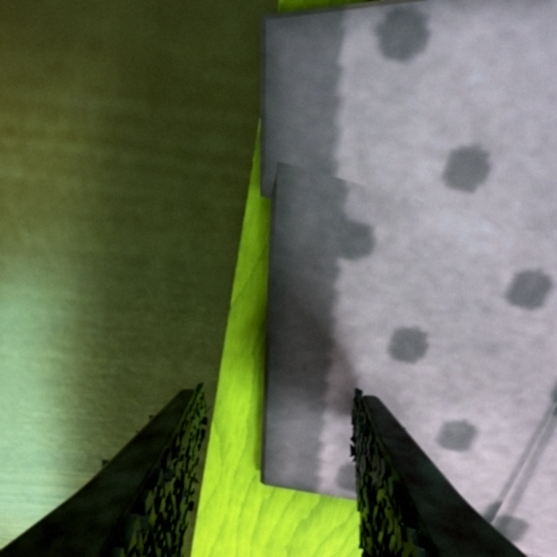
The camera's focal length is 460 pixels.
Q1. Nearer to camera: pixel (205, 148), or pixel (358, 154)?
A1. pixel (358, 154)

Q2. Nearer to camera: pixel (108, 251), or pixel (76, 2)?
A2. pixel (76, 2)

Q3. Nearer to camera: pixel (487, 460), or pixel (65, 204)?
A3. pixel (487, 460)

